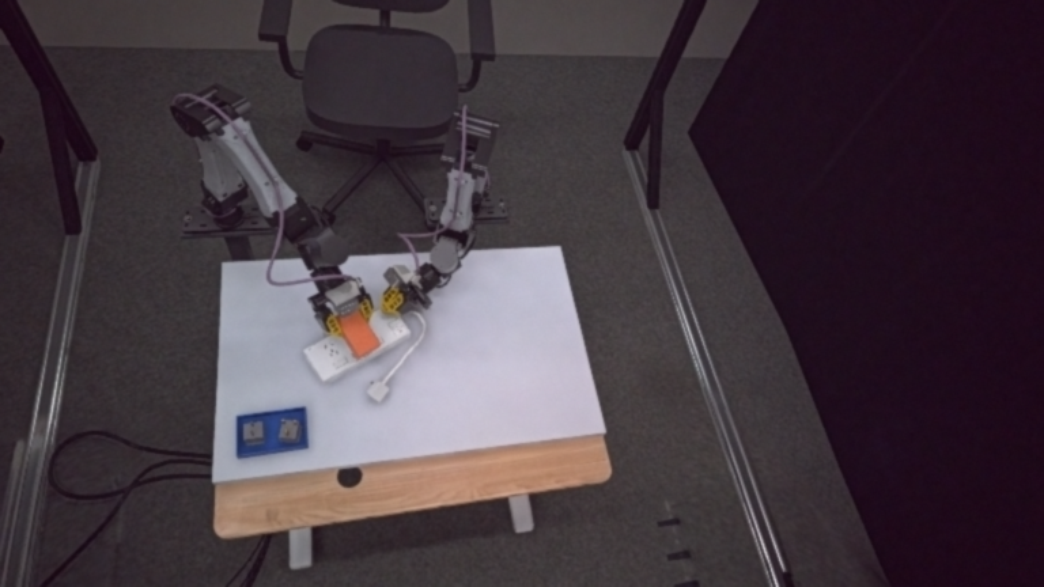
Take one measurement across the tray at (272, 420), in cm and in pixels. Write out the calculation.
True size ≈ 13.3 cm
Opposite edges: (236, 437), (306, 427)
Size in pixels = sqrt((306 - 236)^2 + (437 - 427)^2) = 71 px
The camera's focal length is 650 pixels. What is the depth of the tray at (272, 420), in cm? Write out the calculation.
Distance = focal length * true size / size in pixels = 650 * 13.3 / 71 = 121.8 cm
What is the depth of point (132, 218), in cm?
218.8
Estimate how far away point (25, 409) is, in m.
1.824
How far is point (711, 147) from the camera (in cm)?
270.9
